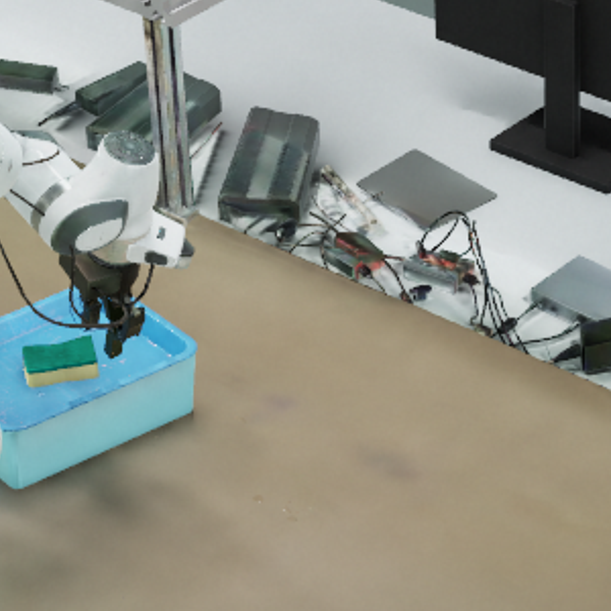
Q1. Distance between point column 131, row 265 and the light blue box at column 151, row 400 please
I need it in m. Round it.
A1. 0.3 m.

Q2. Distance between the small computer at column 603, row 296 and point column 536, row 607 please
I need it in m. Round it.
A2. 0.7 m.

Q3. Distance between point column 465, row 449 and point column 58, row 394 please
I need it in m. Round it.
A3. 0.6 m.

